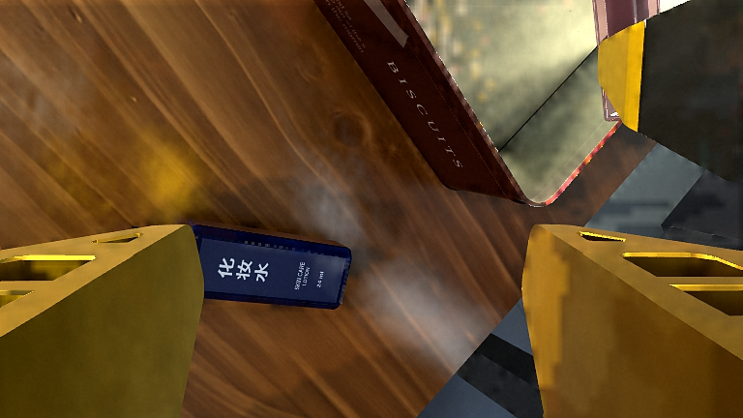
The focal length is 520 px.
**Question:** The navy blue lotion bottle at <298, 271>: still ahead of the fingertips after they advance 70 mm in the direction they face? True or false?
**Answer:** True.

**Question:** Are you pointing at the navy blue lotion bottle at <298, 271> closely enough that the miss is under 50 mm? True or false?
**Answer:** False.

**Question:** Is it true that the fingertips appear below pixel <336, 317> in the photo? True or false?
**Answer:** False.

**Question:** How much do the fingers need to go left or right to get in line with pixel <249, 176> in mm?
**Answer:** Left by 50 mm.

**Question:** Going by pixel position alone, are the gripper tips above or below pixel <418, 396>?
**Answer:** Above.

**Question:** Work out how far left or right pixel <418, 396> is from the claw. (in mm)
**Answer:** Right by 27 mm.

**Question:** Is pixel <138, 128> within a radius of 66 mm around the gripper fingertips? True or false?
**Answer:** False.

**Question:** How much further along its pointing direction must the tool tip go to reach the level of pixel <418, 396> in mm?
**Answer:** About 114 mm.

